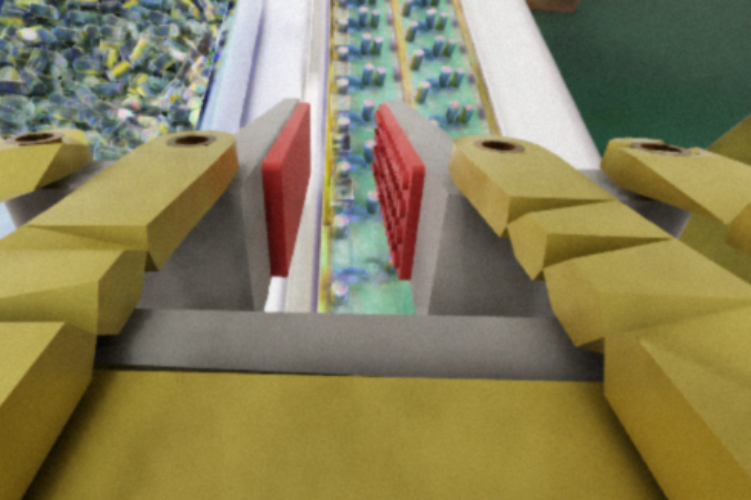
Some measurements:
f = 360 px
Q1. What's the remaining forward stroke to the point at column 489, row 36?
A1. about 6.6 in

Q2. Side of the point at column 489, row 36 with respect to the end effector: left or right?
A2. right

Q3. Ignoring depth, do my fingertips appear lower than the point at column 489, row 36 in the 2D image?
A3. yes

